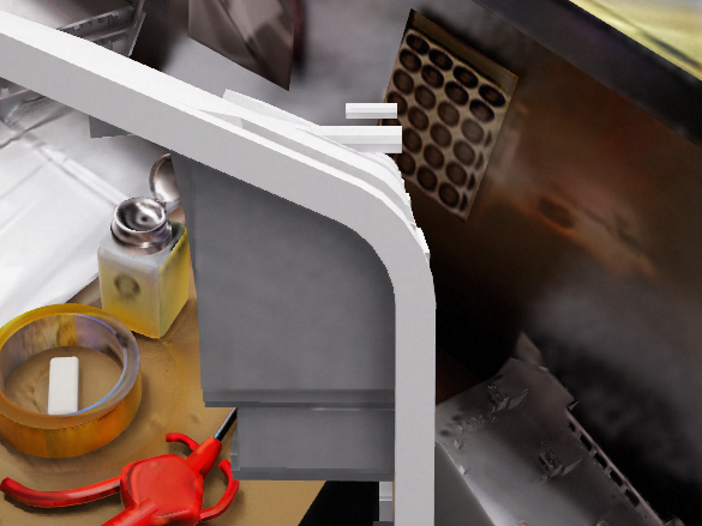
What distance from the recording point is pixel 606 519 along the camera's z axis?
62.8cm

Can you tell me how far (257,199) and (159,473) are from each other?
57.2 centimetres

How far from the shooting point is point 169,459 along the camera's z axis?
0.611m

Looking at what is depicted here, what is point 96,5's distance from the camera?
778 millimetres

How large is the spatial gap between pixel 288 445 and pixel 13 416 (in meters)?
0.582

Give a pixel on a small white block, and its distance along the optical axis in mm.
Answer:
[63,384], 652 mm

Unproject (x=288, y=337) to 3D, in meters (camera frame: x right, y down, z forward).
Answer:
(-0.004, 0.005, 0.063)

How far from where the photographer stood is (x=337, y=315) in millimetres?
63

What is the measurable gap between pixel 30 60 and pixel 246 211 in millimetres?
17

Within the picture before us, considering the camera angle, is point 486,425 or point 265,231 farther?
point 486,425

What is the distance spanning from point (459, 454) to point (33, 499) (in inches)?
11.48

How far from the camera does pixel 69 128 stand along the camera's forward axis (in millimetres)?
806

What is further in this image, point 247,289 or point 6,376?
point 6,376

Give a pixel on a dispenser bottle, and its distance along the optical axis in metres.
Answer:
(165, 277), 0.652 metres

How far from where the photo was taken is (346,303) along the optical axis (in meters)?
0.063

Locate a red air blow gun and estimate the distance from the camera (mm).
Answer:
(166, 509), 585 mm

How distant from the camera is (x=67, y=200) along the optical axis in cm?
75.1

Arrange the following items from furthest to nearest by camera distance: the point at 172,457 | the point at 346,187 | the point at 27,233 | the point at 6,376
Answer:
the point at 27,233, the point at 6,376, the point at 172,457, the point at 346,187

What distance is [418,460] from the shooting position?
0.185 feet

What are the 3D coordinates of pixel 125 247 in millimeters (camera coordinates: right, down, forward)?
(-156, -11, 639)

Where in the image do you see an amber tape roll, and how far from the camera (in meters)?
(65, 440), 0.611 meters
